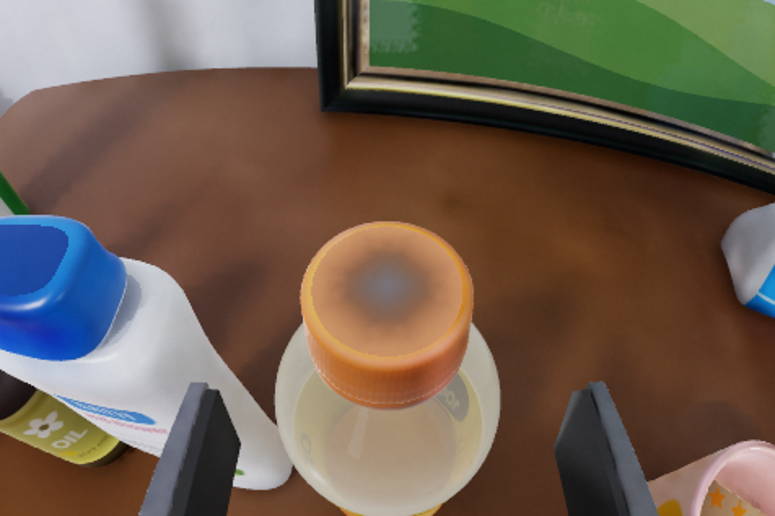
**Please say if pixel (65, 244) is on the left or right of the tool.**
Easy: left.

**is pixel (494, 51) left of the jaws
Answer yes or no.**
no

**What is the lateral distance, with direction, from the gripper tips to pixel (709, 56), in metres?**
0.288 m right or so.

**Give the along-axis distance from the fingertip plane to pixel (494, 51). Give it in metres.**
Approximately 0.361 m.

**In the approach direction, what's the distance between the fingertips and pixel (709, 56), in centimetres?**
About 32.9 cm along the axis.

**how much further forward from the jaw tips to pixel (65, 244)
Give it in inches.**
0.6 in or so.

